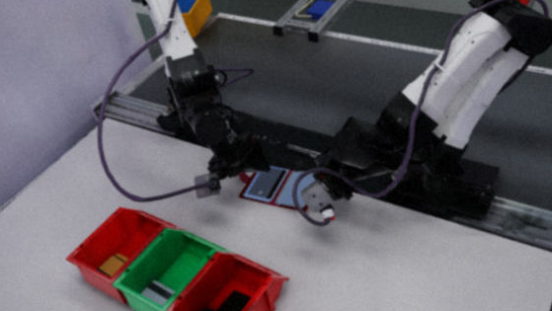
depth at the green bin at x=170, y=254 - 1079 millimeters
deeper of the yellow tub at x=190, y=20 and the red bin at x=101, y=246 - The yellow tub
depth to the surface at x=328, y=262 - 1046 millimeters
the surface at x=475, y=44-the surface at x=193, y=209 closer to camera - The surface at x=475, y=44
